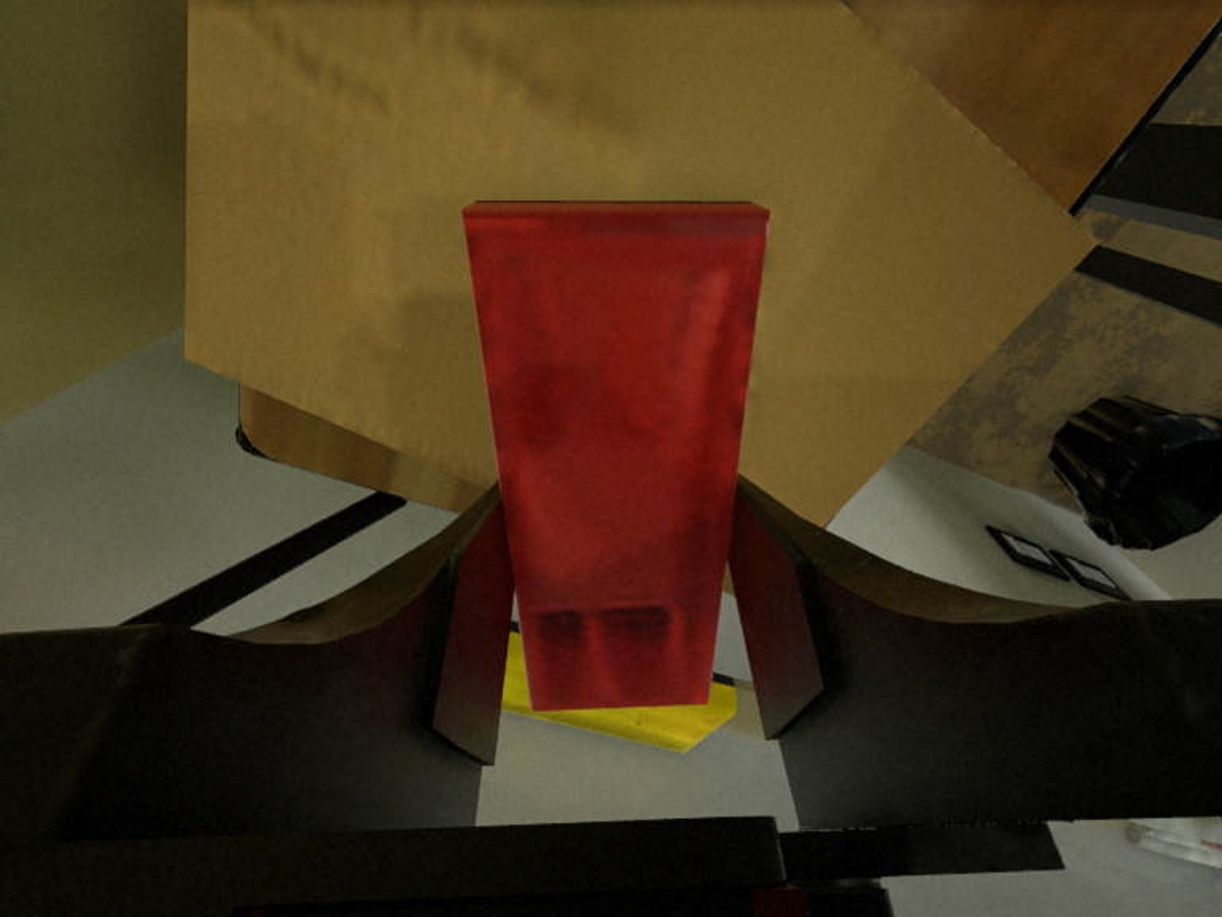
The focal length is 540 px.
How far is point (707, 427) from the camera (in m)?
0.117
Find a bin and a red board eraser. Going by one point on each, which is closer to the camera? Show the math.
Bin: pixel (1163, 494), depth: about 105.6 cm
Red board eraser: pixel (624, 360), depth: about 10.9 cm
Comparison: 10.9 < 105.6
Answer: red board eraser
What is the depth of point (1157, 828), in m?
0.408
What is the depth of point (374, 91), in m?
0.129
